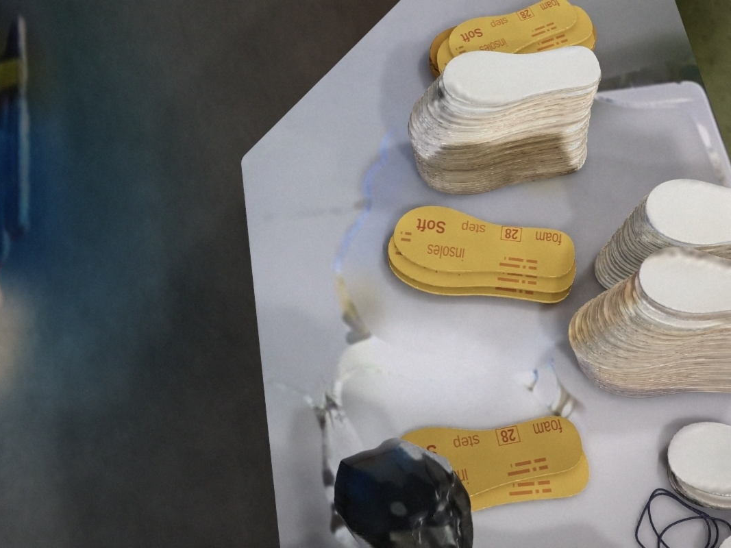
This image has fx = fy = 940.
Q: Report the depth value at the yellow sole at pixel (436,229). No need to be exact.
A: Approx. 105cm
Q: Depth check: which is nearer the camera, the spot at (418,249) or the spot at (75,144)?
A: The spot at (418,249)
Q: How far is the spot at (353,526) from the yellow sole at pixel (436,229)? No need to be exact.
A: Approx. 38cm
